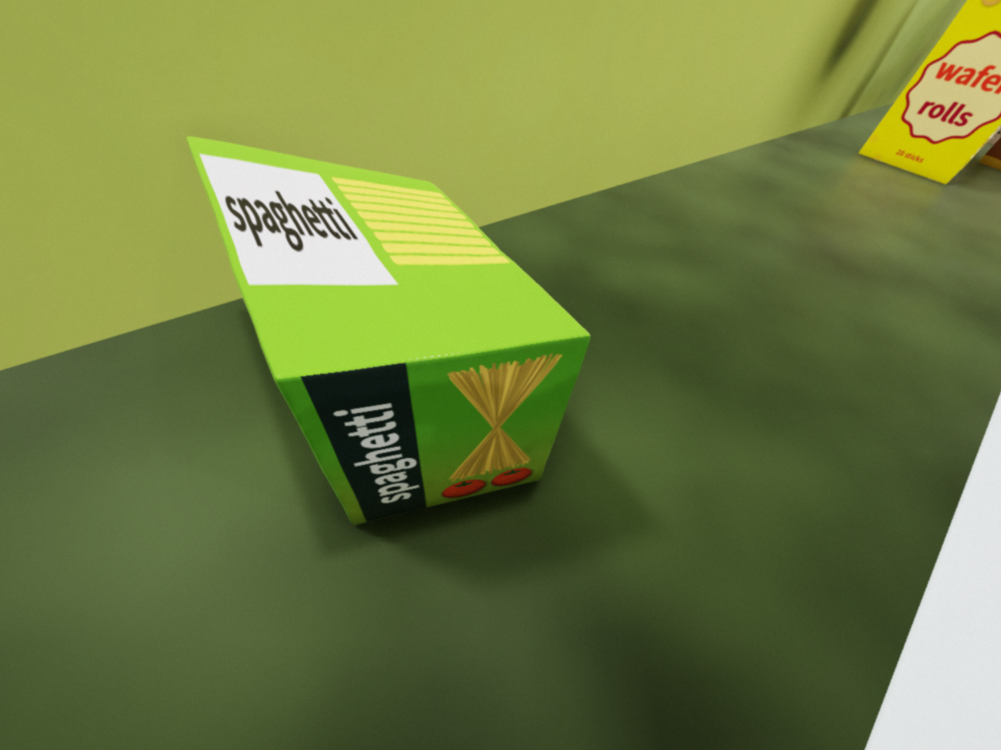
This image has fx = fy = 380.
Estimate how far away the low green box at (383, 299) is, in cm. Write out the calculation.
Real size ≈ 5.6 cm
Opposite edges: (260, 347), (504, 254)
Apparent size = sqrt((504 - 260)^2 + (347 - 254)^2) = 261 px
Depth = focal length * real size / apparent size = 380 * 5.6 / 261 = 8.2 cm
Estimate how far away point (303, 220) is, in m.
0.09
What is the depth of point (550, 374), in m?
0.08
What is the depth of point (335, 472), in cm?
8.6
